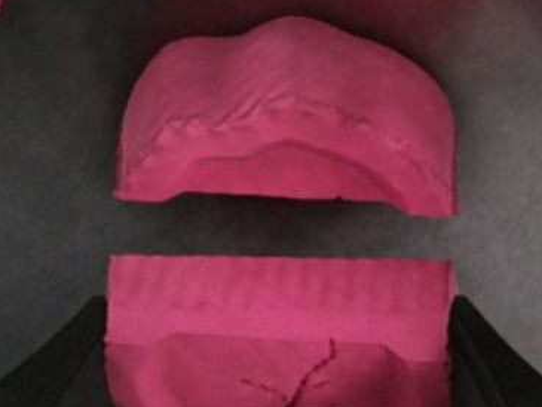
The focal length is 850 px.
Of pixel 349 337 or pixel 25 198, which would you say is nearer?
pixel 349 337

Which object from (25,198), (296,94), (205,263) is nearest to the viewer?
(296,94)

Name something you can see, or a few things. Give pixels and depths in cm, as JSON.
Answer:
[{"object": "pink dough", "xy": [312, 116], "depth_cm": 14.1}]

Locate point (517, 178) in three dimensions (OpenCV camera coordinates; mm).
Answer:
(53, -5, 181)

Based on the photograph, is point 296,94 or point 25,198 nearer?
point 296,94

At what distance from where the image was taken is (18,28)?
0.164m

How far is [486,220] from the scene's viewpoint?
0.619ft

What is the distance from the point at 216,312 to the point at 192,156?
0.098 ft

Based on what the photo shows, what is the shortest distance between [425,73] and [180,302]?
64 millimetres

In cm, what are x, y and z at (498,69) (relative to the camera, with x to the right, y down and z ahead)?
(4.4, -2.6, 16.3)

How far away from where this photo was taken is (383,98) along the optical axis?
5.87 inches

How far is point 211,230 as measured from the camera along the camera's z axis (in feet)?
0.638

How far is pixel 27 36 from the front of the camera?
0.165 meters

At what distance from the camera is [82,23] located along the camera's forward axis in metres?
0.163

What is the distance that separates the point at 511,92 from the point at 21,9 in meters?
0.095

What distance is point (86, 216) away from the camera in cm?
19.3

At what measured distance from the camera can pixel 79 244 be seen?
19.9 cm
